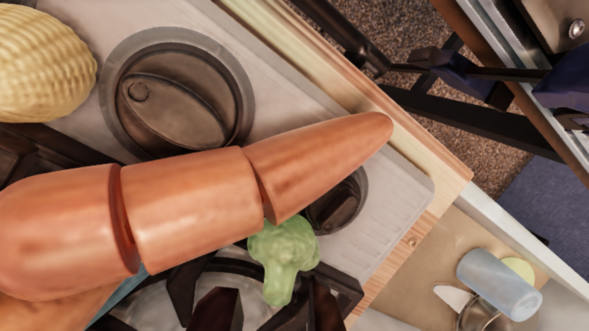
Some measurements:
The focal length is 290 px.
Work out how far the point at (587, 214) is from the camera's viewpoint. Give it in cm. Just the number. 72.9
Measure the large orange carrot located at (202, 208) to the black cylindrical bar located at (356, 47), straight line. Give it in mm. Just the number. 142
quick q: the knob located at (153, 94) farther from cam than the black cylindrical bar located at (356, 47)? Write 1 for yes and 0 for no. 0
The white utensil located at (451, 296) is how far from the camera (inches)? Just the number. 13.9
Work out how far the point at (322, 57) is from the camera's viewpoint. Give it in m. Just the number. 0.140
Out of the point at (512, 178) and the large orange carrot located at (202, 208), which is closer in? large orange carrot located at (202, 208)
